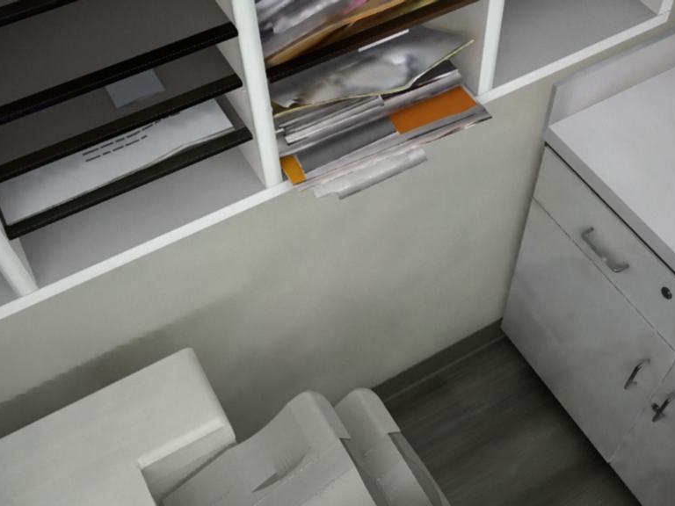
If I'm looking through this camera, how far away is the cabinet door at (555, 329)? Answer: roughly 1.86 m
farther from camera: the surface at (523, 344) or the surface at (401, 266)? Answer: the surface at (523, 344)
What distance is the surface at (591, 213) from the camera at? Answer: roughly 1.52 m
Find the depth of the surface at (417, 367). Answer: roughly 2.10 m
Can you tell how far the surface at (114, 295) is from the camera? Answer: roughly 1.27 m
